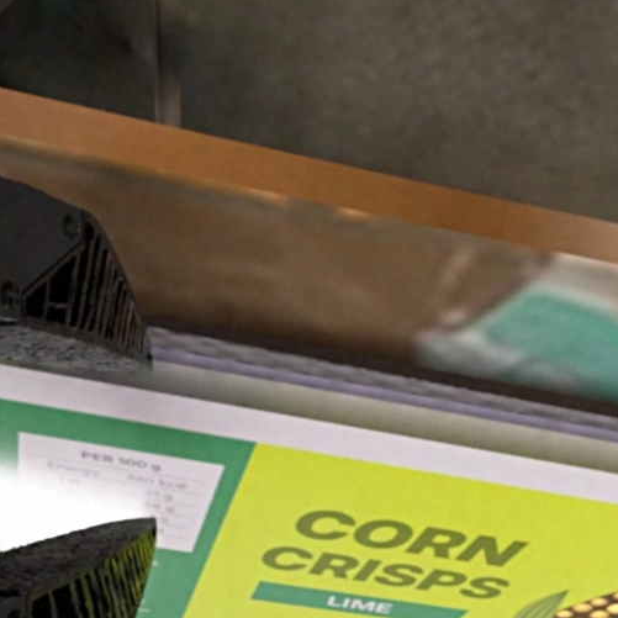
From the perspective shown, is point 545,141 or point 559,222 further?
point 545,141

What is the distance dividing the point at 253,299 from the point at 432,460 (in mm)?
67

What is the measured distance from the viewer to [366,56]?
910 millimetres

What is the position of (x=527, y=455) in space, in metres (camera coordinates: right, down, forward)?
(0.065, 0.044, 0.217)

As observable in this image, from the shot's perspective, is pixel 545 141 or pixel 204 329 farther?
pixel 545 141

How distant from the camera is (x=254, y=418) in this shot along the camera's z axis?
197mm

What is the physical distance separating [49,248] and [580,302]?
0.439ft

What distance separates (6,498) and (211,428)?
7.9 centimetres

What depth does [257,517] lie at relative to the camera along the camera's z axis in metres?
0.232

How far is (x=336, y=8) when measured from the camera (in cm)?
87.9

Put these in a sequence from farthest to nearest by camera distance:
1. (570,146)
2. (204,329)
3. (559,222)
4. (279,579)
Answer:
(570,146) → (279,579) → (204,329) → (559,222)

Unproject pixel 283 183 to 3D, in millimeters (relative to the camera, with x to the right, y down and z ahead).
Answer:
(-6, -31, 196)

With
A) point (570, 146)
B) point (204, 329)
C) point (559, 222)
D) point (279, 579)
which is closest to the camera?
point (559, 222)

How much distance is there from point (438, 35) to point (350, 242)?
0.754 meters

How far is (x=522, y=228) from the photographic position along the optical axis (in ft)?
0.649

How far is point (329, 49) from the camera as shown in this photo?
2.992 feet

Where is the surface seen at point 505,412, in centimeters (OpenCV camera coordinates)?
(5.6, 3.0, 21.0)

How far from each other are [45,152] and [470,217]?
0.105 meters

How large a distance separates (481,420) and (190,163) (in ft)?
0.336

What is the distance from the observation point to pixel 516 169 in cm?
97.8

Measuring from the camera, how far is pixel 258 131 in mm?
996

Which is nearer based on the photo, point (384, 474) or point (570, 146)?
point (384, 474)

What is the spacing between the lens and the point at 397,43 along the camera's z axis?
0.894 m
